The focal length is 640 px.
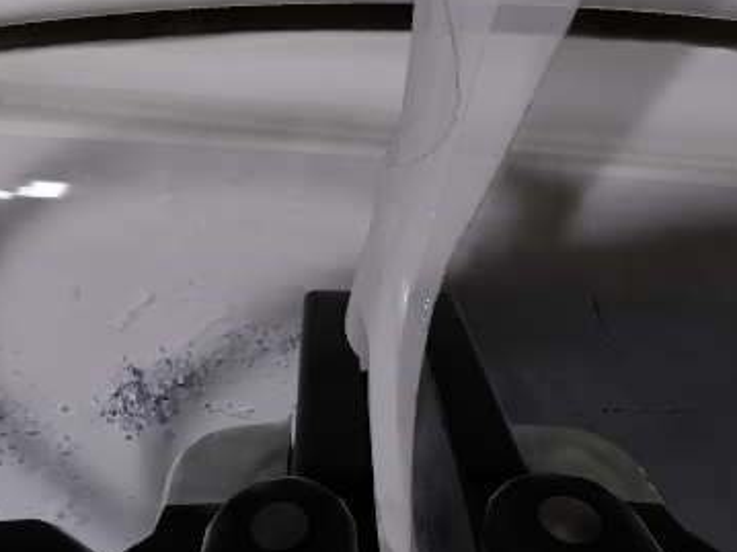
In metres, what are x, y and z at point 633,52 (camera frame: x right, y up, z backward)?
(0.064, 0.054, -0.160)

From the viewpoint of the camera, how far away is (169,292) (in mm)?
136

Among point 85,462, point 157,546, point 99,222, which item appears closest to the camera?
point 157,546

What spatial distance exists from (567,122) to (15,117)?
0.123m

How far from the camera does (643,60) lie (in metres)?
0.159

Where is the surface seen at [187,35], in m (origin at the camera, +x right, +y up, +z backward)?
(-0.042, 0.056, -0.146)

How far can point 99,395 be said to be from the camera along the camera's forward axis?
146 mm

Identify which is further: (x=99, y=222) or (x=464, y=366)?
(x=99, y=222)

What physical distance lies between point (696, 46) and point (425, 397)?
13.5 cm

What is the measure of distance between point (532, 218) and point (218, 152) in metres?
0.068

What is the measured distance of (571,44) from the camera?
158 millimetres

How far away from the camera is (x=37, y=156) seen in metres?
0.128

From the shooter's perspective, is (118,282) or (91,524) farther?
(91,524)

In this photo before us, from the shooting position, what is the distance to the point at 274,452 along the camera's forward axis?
0.062m

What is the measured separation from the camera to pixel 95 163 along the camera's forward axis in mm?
130

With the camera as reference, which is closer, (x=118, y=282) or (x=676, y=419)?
(x=118, y=282)

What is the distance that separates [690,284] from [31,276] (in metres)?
0.142

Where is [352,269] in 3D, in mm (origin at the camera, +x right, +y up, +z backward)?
(-4, 1, -137)

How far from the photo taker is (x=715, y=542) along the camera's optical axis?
0.578 feet

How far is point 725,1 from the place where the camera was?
0.135 metres

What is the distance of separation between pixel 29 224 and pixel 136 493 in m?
0.074

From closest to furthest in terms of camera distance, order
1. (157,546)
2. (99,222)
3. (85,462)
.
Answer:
(157,546)
(99,222)
(85,462)

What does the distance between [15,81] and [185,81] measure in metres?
0.038
